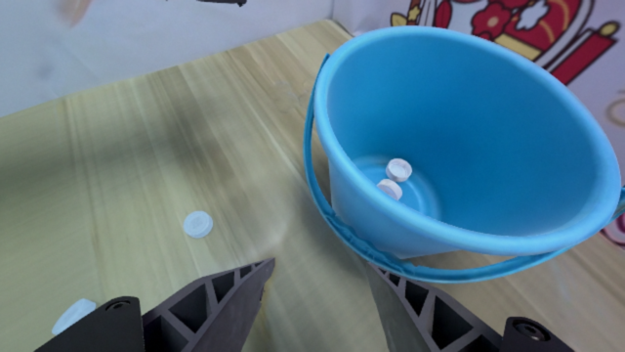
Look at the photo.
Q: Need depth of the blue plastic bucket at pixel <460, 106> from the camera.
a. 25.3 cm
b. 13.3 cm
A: a
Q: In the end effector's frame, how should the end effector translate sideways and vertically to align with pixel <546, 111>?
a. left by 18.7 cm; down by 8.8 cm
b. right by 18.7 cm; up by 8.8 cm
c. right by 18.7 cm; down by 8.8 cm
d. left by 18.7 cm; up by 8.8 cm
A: b
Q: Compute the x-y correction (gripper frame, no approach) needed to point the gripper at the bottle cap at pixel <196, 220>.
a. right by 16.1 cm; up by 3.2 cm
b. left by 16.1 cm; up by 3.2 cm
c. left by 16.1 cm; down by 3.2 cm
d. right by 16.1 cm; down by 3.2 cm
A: c
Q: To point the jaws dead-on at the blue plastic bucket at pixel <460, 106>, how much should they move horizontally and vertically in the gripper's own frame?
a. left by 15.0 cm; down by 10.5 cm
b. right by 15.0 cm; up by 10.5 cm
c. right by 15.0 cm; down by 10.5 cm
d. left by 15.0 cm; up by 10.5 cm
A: b
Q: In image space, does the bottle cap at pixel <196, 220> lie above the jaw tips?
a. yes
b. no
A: a
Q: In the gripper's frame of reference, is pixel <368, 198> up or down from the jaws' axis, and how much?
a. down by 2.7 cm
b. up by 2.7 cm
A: b
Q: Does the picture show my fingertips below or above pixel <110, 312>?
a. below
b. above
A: b
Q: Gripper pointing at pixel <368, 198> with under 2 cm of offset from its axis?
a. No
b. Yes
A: a
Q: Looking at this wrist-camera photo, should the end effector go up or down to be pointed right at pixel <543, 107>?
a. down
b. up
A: b
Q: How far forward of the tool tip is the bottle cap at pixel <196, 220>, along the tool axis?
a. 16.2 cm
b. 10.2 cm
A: a
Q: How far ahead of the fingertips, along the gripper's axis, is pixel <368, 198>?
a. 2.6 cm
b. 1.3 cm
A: a
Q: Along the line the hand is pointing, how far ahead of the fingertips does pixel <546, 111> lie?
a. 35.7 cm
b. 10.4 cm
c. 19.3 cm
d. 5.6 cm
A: b
